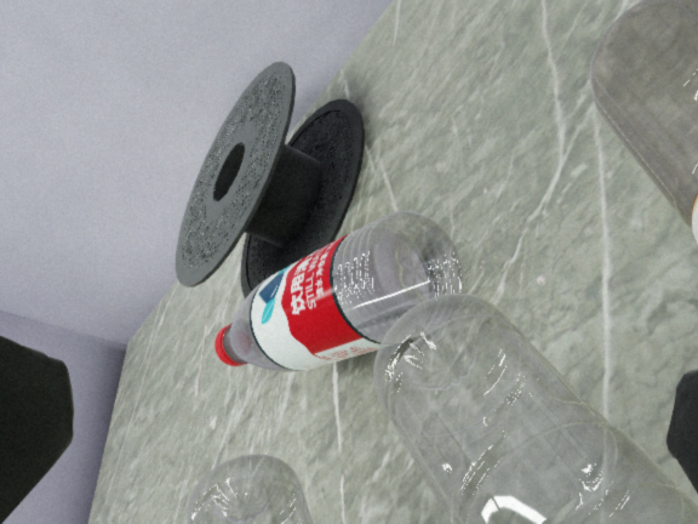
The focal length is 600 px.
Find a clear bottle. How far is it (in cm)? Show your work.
Position in the image: (285, 328)
Opposite edges: (314, 252), (368, 351)
Size in pixels = sqrt((368 - 314)^2 + (351 - 252)^2) = 113 px
Physical size ≈ 6.0 cm
Distance = focal length * physical size / size in pixels = 600 * 6.0 / 113 = 31.9 cm
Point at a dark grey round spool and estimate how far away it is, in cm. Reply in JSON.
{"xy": [307, 201], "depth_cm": 49.2}
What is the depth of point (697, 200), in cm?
17.0
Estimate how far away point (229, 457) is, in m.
0.459
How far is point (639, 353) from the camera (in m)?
0.220
